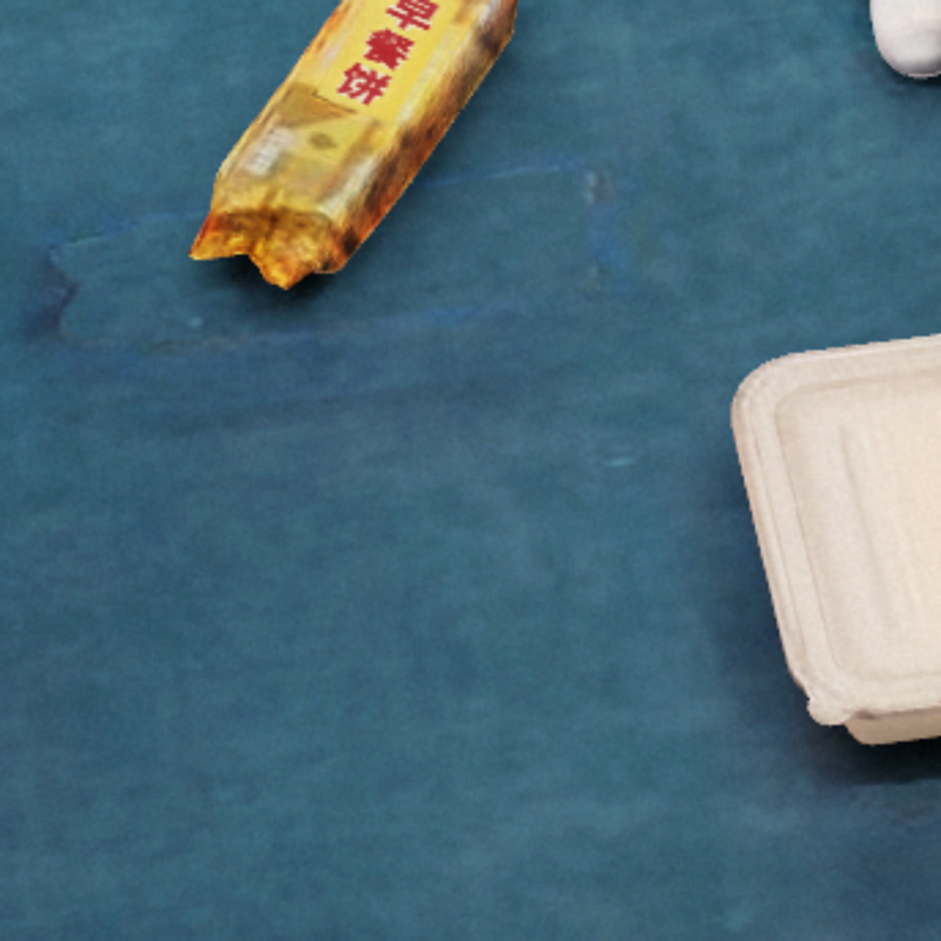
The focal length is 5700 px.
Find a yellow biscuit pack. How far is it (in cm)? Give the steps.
Location: (466, 1)
Opposite edges: (293, 68), (423, 163)
Size in the image = √((423 - 293)² + (163 - 68)²) = 161 px
Real size ≈ 6.7 cm
Depth = focal length · real size / size in the image = 5700 · 6.7 / 161 = 237.2 cm
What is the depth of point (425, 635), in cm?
220.6
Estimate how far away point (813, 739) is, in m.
2.153
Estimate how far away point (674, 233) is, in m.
2.352
